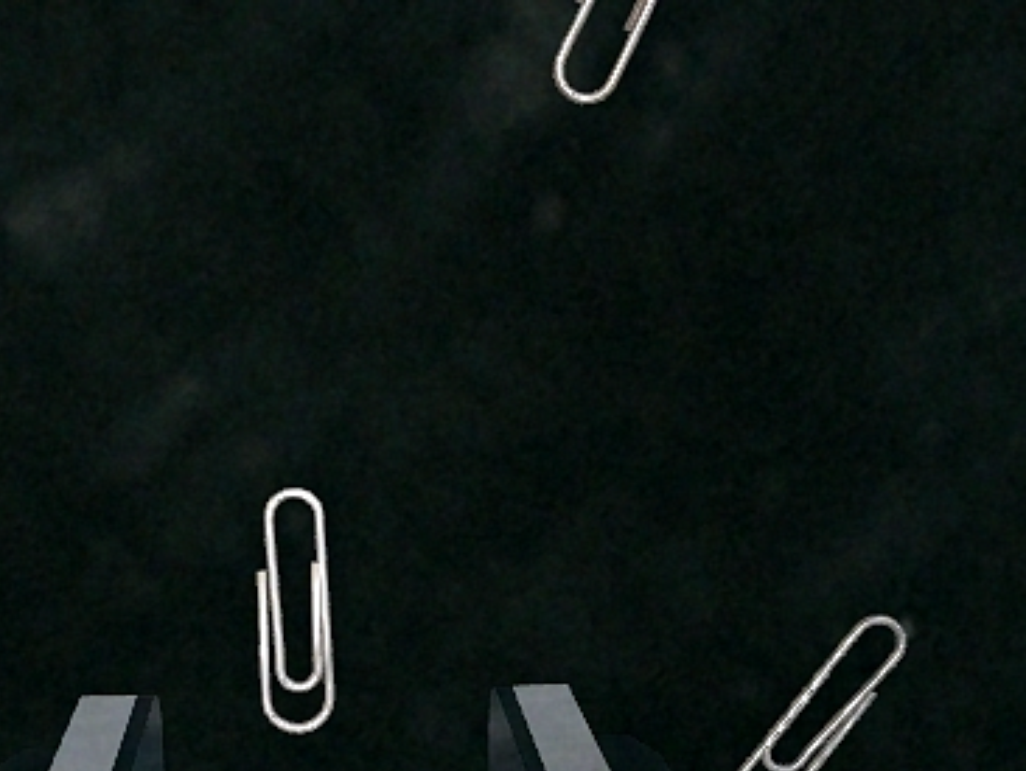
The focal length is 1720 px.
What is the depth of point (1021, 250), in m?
0.190
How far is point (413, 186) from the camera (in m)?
0.186
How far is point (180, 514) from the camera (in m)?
0.195
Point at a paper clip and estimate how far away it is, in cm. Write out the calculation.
Pixel: (320, 663)
Opposite edges: (288, 488), (299, 731)
Span in the image = sqrt((299 - 288)^2 + (731 - 488)^2) = 243 px
Real span ≈ 2.9 cm
Distance from the camera = focal length * real span / span in the image = 1720 * 2.9 / 243 = 20.5 cm
